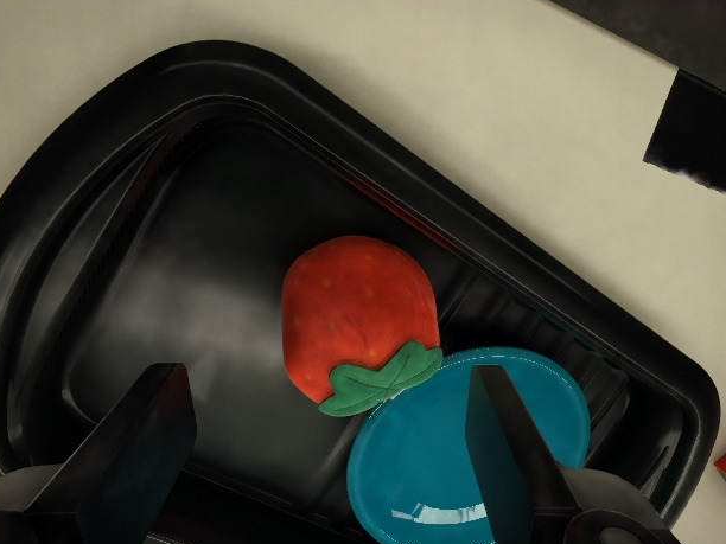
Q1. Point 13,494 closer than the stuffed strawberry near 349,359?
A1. yes

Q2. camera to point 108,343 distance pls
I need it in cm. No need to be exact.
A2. about 14 cm

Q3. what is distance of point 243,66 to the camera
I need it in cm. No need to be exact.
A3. about 10 cm

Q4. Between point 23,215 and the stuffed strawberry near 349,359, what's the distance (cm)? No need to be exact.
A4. about 9 cm

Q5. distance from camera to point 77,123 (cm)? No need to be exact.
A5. about 10 cm

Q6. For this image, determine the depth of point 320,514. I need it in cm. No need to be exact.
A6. about 17 cm

